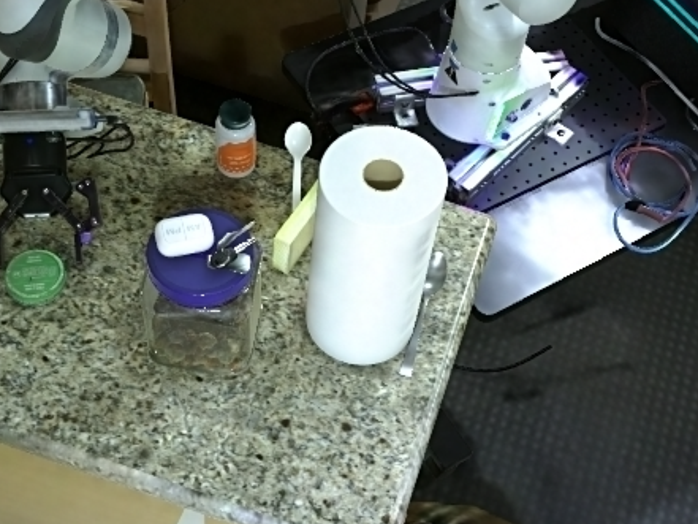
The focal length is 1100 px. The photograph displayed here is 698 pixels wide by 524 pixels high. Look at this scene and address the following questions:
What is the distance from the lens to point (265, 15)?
2.429 meters

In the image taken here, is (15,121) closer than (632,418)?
Yes

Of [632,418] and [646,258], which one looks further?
[646,258]

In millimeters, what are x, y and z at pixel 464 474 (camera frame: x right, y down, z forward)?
(240, 440, 2268)

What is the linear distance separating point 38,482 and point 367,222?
20.68 inches

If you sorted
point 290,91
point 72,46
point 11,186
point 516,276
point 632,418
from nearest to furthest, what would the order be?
1. point 72,46
2. point 11,186
3. point 516,276
4. point 632,418
5. point 290,91

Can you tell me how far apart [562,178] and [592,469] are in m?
0.791

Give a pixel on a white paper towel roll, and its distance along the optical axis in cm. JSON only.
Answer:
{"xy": [377, 296], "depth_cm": 117.0}

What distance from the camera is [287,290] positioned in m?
1.347

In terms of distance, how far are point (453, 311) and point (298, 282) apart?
19.4 centimetres

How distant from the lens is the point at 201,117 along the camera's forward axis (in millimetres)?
2755

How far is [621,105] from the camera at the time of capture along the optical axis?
1.855 metres

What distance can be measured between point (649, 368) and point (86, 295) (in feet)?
4.943

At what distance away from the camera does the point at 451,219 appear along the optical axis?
1.426m

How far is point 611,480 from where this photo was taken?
89.91 inches

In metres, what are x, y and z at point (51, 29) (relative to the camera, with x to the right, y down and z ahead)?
(-0.322, -0.252, 1.189)

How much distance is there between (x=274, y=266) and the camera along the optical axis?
135.8 centimetres

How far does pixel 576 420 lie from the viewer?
7.731ft

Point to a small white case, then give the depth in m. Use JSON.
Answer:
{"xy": [181, 239], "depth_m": 1.141}
